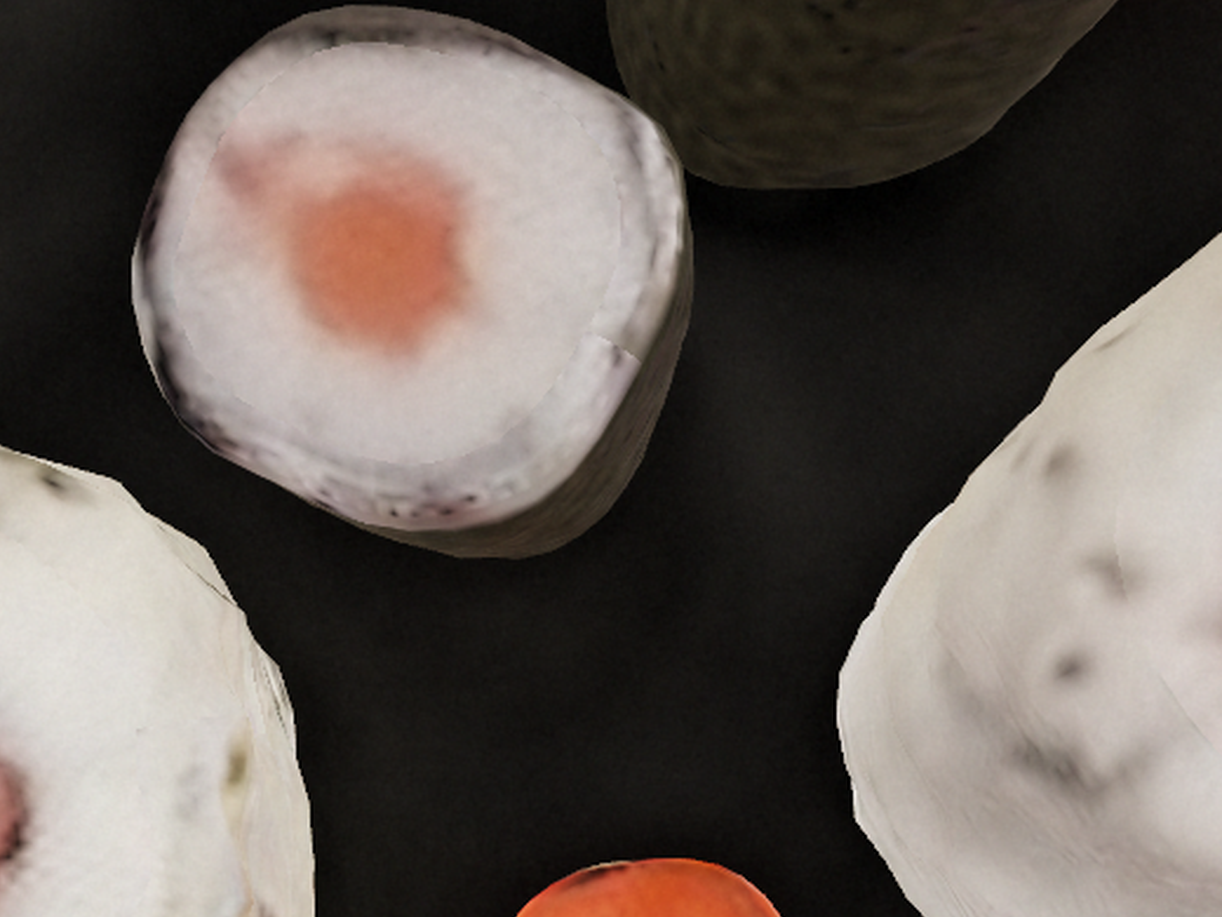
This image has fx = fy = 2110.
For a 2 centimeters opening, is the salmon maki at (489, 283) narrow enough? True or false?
False.
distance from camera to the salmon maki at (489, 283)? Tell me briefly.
About 11.9 centimeters.
